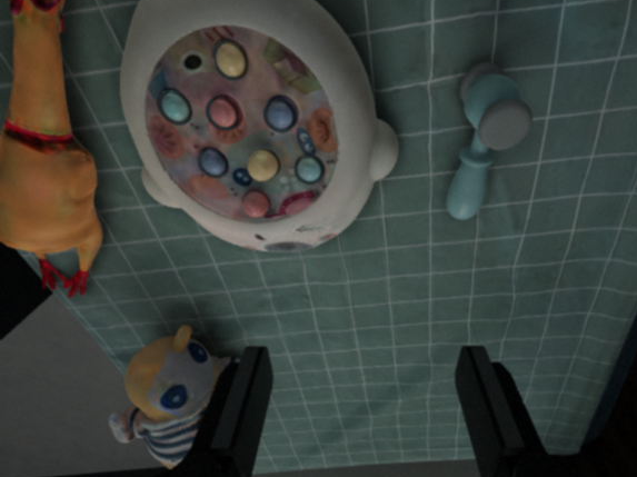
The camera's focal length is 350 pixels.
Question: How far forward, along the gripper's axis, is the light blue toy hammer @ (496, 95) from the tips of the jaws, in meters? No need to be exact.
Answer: The light blue toy hammer @ (496, 95) is 0.17 m ahead.

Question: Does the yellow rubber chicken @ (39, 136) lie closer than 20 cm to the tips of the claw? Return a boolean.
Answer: False

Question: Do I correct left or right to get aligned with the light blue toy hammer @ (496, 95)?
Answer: Going by the photo, right.

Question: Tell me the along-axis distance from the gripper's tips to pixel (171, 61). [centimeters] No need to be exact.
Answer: 18 cm forward.

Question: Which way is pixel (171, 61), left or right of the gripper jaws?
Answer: Left, I think.

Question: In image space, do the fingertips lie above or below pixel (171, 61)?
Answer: In the image, the fingertips are below pixel (171, 61).

